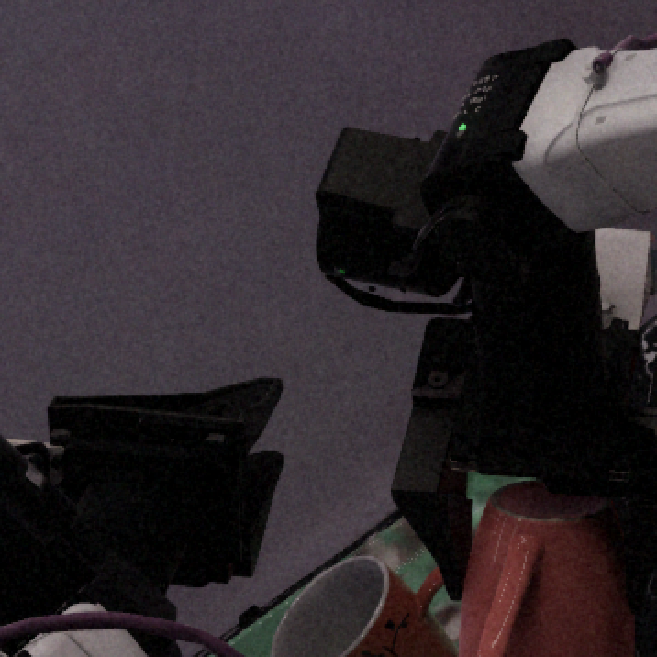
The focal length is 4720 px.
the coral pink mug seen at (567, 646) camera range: 7 feet.
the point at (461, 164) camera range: 7 feet.
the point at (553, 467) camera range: 7 feet.
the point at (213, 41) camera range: 9 feet.
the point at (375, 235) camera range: 7 feet.
